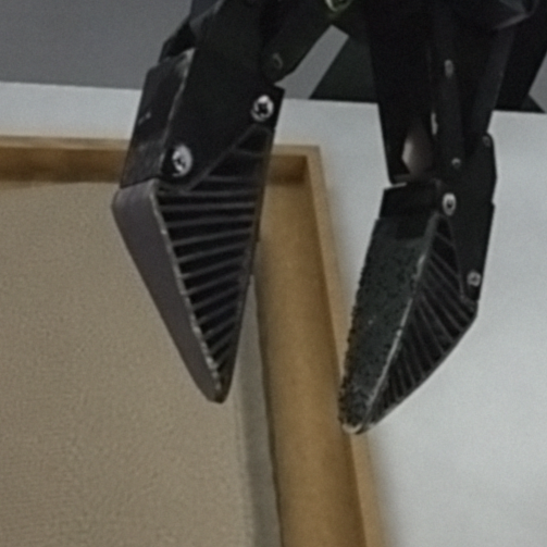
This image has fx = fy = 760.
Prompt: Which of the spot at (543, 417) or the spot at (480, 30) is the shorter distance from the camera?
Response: the spot at (480, 30)

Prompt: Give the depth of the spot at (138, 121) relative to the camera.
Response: approx. 19.5 centimetres

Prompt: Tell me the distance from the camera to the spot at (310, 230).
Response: approx. 42.5 centimetres

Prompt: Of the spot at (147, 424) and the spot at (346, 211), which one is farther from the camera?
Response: the spot at (346, 211)

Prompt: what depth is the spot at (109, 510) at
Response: approx. 29.7 centimetres

